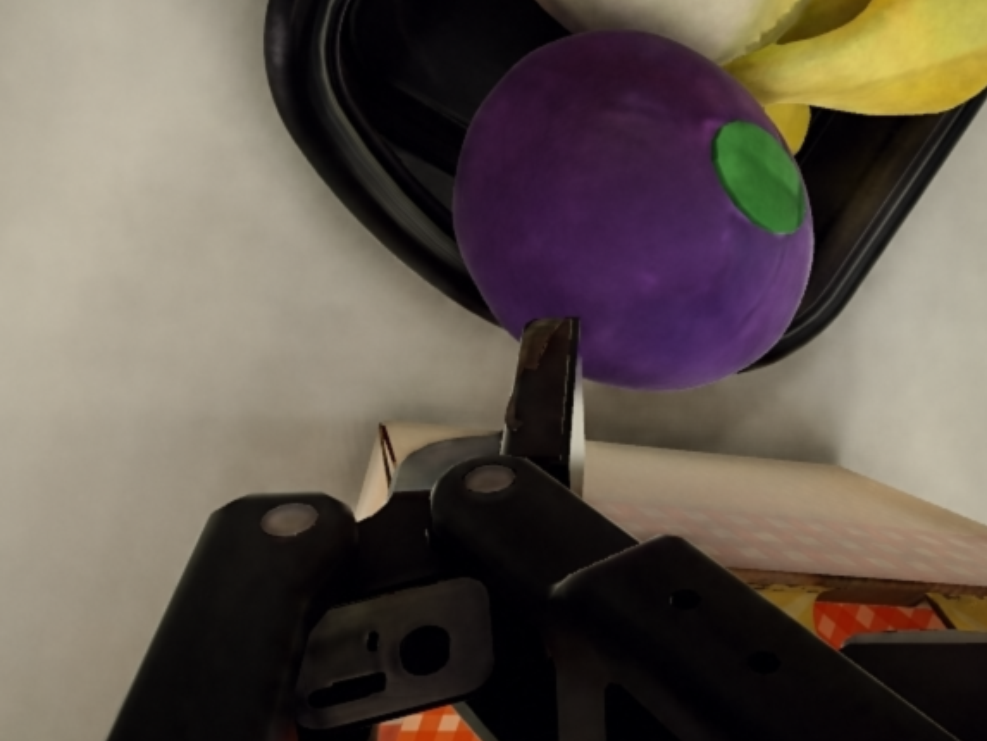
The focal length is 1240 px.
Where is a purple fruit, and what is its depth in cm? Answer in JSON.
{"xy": [645, 219], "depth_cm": 20.7}
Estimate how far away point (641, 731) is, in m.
0.102
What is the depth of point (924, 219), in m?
0.336
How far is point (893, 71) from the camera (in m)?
0.240
